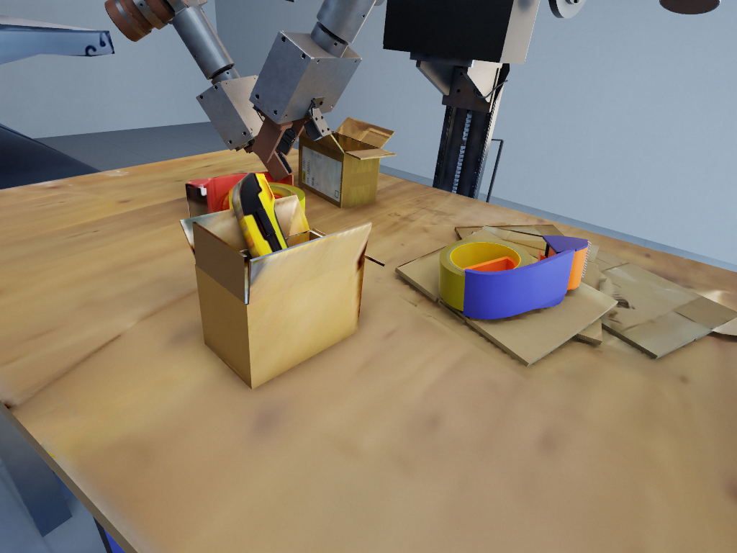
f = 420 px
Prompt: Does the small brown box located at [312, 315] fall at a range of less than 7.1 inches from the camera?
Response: No.

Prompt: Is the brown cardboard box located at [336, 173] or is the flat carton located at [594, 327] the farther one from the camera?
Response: The farther one is the brown cardboard box.

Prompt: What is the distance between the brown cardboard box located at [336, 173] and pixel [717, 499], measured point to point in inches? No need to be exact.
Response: That's roughly 25 inches.

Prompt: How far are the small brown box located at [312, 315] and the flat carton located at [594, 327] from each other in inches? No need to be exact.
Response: 12 inches or so.

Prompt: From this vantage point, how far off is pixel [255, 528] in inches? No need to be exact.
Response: Looks like 10 inches.

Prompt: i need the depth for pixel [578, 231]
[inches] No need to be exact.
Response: That's 30 inches.

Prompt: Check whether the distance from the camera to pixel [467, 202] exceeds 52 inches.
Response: No.

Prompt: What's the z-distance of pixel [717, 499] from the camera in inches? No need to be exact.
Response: I'd estimate 12 inches.

